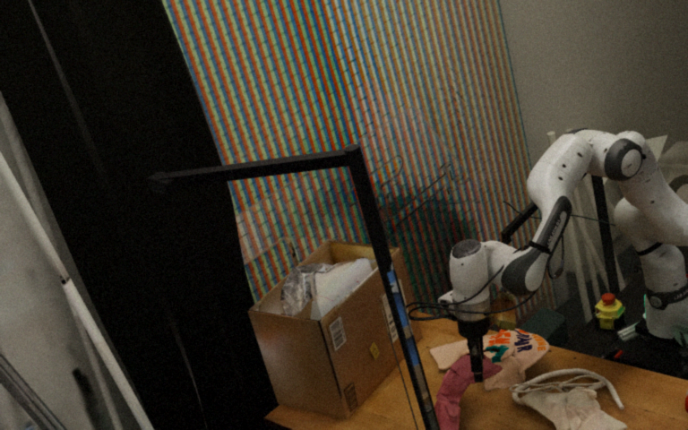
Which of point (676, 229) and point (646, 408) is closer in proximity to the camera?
point (646, 408)

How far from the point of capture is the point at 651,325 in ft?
8.509

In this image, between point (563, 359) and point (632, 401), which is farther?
point (563, 359)

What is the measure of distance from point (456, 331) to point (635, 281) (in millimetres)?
663

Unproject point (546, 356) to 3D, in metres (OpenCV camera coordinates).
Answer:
(0.548, 0.381, 2.487)

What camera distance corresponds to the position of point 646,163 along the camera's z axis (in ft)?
7.598

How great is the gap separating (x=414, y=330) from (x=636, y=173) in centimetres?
80.2

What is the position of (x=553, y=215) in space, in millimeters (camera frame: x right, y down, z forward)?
(483, 1, 2127)

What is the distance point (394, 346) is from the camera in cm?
260.4

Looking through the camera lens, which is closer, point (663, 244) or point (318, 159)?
point (318, 159)

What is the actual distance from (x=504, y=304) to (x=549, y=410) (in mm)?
282

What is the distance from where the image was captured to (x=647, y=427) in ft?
7.030

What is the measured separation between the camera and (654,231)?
2.429 metres

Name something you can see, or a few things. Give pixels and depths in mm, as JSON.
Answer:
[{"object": "thick white rope", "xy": [571, 372], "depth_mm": 2382}, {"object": "stop button", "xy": [613, 321], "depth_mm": 2707}]

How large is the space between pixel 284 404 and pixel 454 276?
2.411 feet

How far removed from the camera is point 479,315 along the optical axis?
2.154 meters

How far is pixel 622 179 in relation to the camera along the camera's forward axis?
222.1cm

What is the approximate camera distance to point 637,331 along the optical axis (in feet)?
8.690
